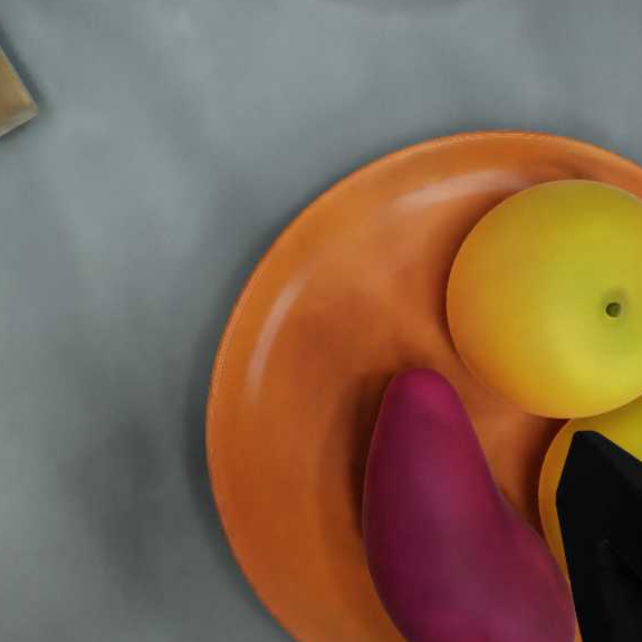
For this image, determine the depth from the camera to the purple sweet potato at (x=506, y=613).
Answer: Around 22.7 centimeters.
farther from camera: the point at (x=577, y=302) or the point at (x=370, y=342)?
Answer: I think the point at (x=370, y=342).
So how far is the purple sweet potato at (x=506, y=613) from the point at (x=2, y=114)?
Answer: Close to 20.7 centimeters.
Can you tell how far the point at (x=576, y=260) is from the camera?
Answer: It's roughly 22.1 centimeters from the lens.
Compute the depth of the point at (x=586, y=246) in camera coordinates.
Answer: I'd say 22.1 centimeters.
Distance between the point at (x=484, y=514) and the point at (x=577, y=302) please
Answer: Estimated: 6.8 centimeters.
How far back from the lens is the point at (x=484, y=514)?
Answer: Maybe 23.1 centimeters.
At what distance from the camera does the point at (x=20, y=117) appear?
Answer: I'd estimate 23.6 centimeters.
